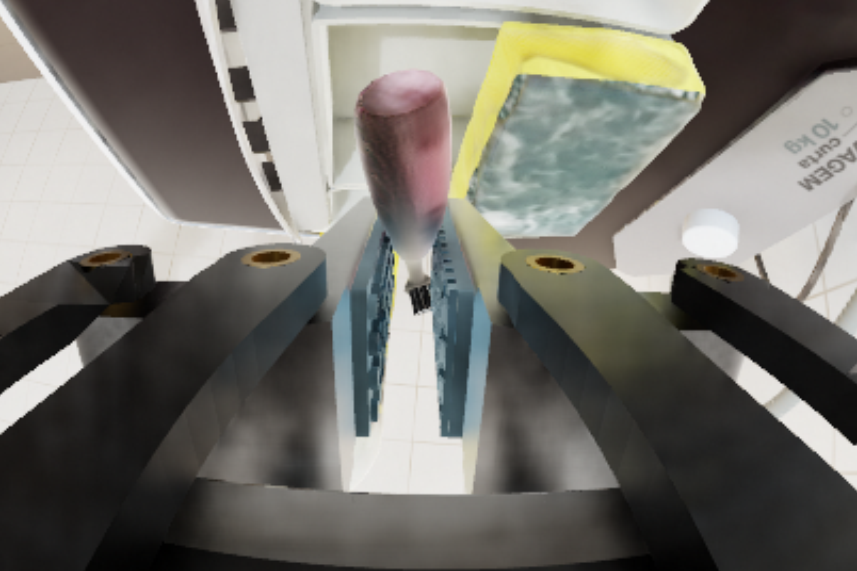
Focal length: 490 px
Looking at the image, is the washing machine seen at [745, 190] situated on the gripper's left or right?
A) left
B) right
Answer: B
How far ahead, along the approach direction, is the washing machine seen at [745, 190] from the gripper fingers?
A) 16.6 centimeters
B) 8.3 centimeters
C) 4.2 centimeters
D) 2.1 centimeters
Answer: A
